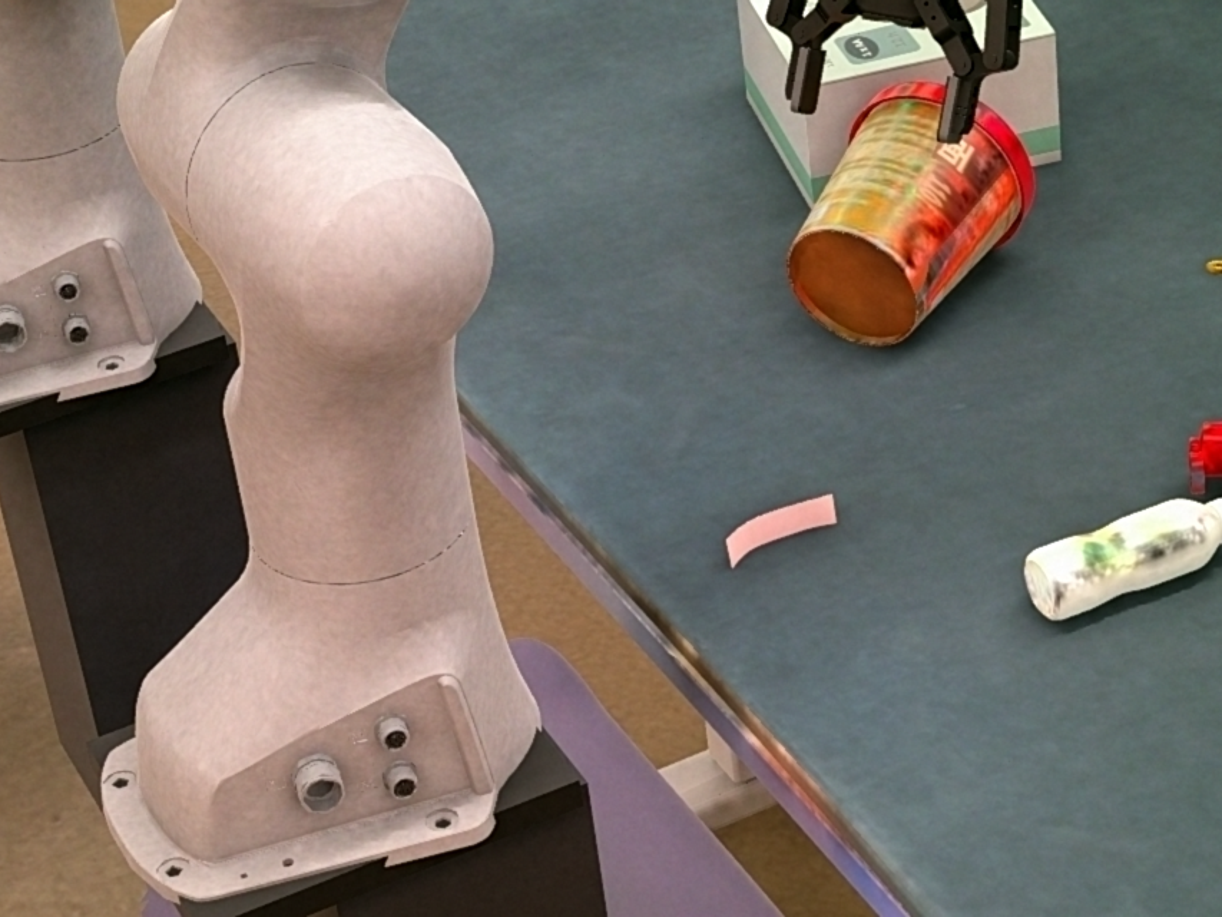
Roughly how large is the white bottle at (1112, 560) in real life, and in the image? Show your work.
Real size ≈ 10.8 cm
Endpoints: (1028, 591), (1221, 521)
Size in pixels = √((1221 - 1028)² + (591 - 521)²) = 205 px
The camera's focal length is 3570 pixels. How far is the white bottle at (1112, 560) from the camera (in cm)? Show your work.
Distance from the camera = focal length × real size / size in pixels = 3570 × 10.8 / 205 = 188.1 cm
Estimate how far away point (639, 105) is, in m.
2.362
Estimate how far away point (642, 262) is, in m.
2.196
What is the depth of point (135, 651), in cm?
225.7
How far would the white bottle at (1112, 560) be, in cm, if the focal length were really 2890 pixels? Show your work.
Distance from the camera = focal length × real size / size in pixels = 2890 × 10.8 / 205 = 152.3 cm
